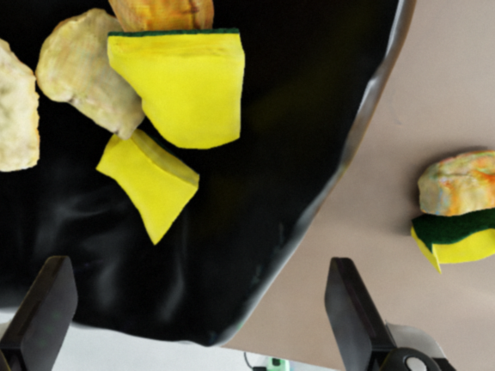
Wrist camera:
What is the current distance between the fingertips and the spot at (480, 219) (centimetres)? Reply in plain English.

Measured at the fingertips, my distance to the spot at (480, 219) is 28.0 centimetres.

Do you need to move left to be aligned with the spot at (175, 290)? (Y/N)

Y.

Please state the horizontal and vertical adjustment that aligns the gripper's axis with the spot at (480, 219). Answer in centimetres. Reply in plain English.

The sideways and vertical offset from the gripper's axis to the spot at (480, 219) is 22.1 centimetres right and 7.9 centimetres down.

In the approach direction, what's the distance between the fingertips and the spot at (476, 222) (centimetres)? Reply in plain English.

Depth-wise, along the approach, the spot at (476, 222) lies in front of the fingers by 15.0 centimetres.

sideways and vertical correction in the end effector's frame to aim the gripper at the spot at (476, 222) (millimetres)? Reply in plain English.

Aligning the claw with the spot at (476, 222) in the gripper's frame takes 218 millimetres right and 81 millimetres down.

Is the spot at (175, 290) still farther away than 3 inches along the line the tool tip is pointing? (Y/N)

Y.

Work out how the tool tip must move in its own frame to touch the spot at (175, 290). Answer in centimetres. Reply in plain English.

Measured from the fingertips in the gripper's own frame, the spot at (175, 290) lies 2.1 centimetres left, 10.2 centimetres down and 9.4 centimetres forward.

